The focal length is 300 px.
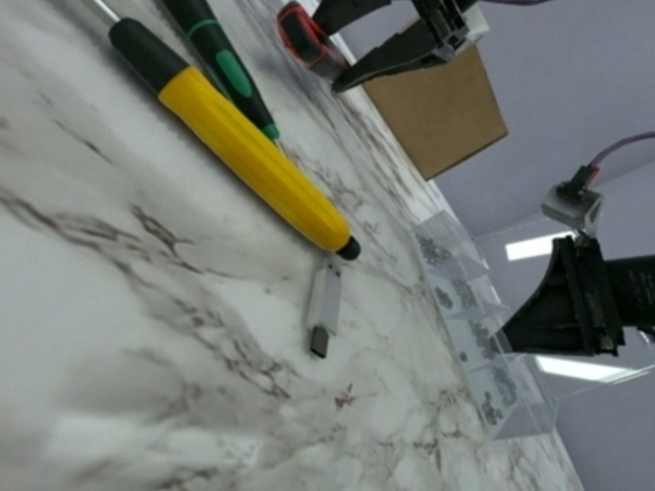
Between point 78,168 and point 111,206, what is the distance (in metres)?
0.011

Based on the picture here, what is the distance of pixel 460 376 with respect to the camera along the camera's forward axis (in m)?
0.243

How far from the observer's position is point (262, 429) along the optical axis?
0.289 ft

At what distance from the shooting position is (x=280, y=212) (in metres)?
0.130

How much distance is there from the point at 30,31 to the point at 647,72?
0.986 m

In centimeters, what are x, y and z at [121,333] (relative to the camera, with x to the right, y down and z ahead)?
(-4.4, 1.9, 7.2)

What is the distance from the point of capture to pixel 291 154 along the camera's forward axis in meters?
0.173

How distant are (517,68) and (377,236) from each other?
637 millimetres

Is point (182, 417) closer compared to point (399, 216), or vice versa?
point (182, 417)

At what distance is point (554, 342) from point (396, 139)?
0.423 m

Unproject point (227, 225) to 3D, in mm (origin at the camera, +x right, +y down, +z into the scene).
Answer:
(-34, -8, 110)

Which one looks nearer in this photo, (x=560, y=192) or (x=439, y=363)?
(x=439, y=363)

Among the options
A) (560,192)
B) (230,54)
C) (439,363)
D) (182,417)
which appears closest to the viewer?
(182,417)

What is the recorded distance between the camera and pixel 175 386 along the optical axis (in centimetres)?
7.6

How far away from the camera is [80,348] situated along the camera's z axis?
0.066 meters

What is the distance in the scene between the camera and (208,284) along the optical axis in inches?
3.71

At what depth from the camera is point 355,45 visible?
1.867 ft
